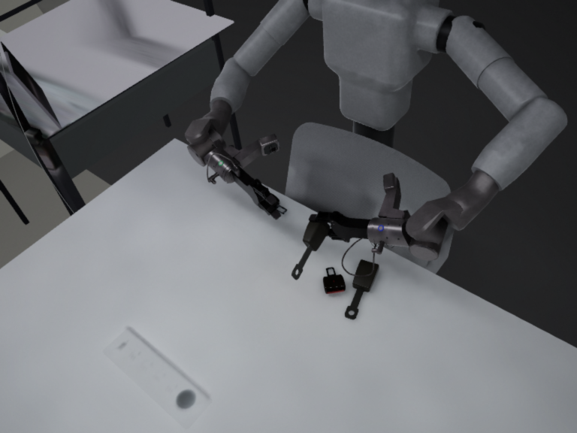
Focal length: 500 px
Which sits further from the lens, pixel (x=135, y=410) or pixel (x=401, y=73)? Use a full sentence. Of pixel (x=401, y=73) and pixel (x=135, y=410), the more distant from the viewpoint is pixel (x=401, y=73).
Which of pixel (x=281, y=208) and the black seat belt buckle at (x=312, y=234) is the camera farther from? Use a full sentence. Of pixel (x=281, y=208) and the black seat belt buckle at (x=312, y=234), the one with the larger depth is pixel (x=281, y=208).
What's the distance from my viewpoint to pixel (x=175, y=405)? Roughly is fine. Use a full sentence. The distance between the lens and pixel (x=175, y=405) is 108 cm.
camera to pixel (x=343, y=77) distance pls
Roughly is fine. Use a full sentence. Relative to the camera, pixel (x=343, y=77) sits at a depth of 138 cm.
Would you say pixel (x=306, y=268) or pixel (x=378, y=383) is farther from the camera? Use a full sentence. Between pixel (x=306, y=268) and pixel (x=378, y=383), the one lying at greater depth is pixel (x=306, y=268).
